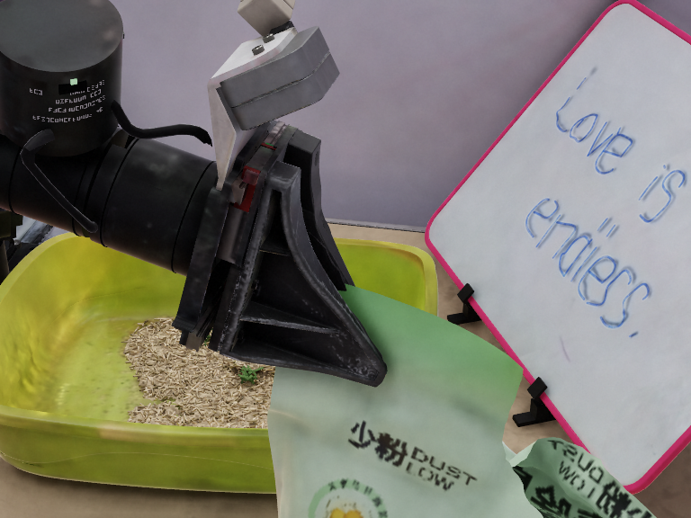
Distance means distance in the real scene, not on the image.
distance from pixel (415, 125) to pixel (478, 486) is roughly 72.6 cm
Out of pixel (587, 27) and pixel (628, 306), closest to the camera is pixel (628, 306).
The camera is separated from pixel (86, 256) by 115.9 cm.
Seen from the camera, pixel (415, 125) lies at a depth of 132.2 cm.
Measured from the camera, pixel (579, 129) is 115.5 cm away.
In camera coordinates, pixel (5, 481) has a depth of 99.1 cm.
Between pixel (5, 481) and pixel (86, 256), the distance is 24.4 cm.
Relative to the camera, pixel (478, 486) sits at a depth of 64.0 cm.
